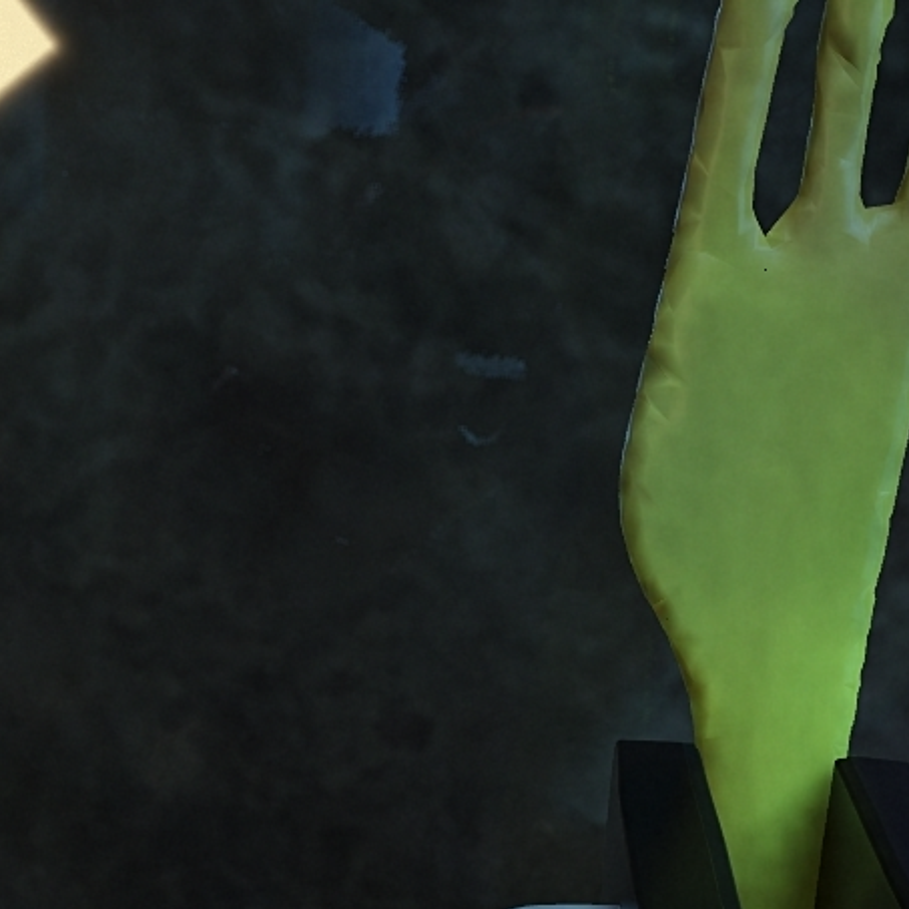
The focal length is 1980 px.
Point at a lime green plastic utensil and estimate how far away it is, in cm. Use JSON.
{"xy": [755, 408], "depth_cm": 15.3}
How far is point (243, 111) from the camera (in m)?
0.213
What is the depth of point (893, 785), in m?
0.160
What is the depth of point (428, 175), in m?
0.215
